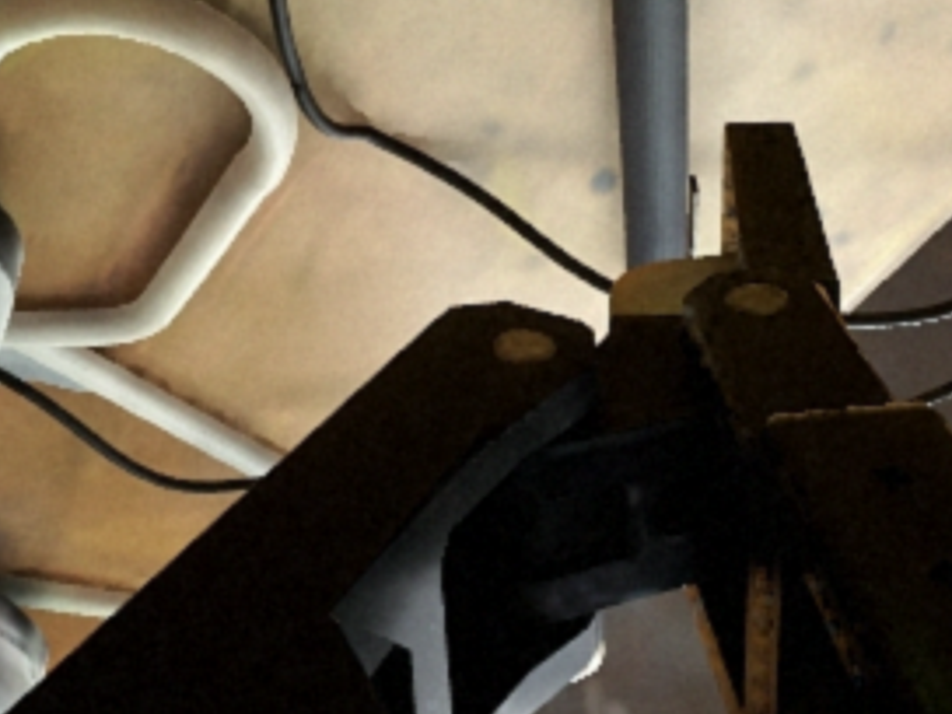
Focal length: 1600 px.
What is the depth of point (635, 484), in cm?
11.8
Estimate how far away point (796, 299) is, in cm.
12.3
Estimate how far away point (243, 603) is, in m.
0.091
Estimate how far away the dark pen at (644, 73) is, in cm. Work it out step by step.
Physical span ≈ 1.2 cm
Endpoints: (616, 74), (689, 72)
Span in the image = √((689 - 616)² + (74 - 72)²) = 73 px
Depth = focal length × physical span / span in the image = 1600 × 1.2 / 73 = 26.3 cm
